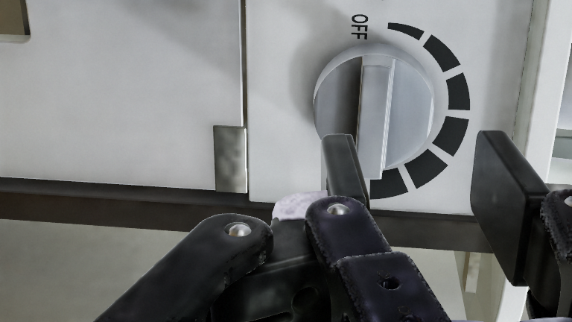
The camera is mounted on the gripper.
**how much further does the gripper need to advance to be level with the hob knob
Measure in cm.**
about 3.7 centimetres

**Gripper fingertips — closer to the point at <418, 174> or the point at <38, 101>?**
the point at <418, 174>

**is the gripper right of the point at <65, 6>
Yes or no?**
yes

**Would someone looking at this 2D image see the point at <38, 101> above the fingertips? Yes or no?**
yes

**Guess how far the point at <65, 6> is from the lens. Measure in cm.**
about 22.9 centimetres

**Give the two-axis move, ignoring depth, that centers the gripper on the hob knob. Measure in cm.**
left 0.1 centimetres / up 1.0 centimetres

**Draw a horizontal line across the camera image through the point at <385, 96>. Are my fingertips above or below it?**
below

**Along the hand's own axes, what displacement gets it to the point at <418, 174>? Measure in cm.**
right 1.5 centimetres / down 3.0 centimetres / forward 5.7 centimetres

